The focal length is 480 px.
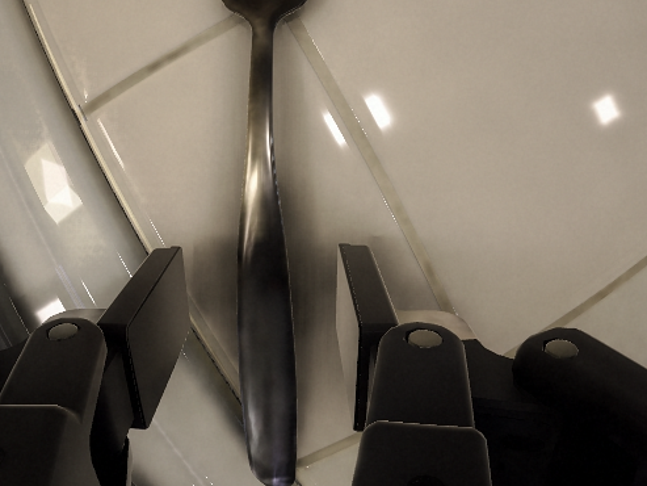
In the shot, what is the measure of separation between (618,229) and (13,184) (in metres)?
0.172

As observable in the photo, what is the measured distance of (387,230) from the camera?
0.379ft

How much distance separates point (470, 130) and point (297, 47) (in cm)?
4.7

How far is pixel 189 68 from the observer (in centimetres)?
10.6

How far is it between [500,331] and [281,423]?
6.3cm

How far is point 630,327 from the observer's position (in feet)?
0.406

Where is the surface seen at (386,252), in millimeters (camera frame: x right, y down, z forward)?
(15, 2, 116)

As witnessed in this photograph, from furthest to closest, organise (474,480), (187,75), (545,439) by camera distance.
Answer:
(187,75)
(545,439)
(474,480)

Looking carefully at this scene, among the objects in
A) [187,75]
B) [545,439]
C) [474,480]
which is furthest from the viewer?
[187,75]

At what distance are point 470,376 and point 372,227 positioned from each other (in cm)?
5.8

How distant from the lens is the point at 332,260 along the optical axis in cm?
11.6

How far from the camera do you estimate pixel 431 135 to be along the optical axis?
4.40 inches

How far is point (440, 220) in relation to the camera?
11.6 cm

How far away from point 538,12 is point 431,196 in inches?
2.30

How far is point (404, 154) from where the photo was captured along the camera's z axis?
4.42 inches

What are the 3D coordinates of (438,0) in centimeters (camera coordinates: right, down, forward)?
(2.9, -6.0, 10.6)

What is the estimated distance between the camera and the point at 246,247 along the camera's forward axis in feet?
0.340

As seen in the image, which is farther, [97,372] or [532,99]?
[532,99]

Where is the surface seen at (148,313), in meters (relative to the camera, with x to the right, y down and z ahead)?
(-0.030, 0.013, 0.079)

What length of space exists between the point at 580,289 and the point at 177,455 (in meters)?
0.125

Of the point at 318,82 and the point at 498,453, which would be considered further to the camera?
the point at 318,82

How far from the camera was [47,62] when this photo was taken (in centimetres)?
11.1

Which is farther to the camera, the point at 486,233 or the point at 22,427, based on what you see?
the point at 486,233
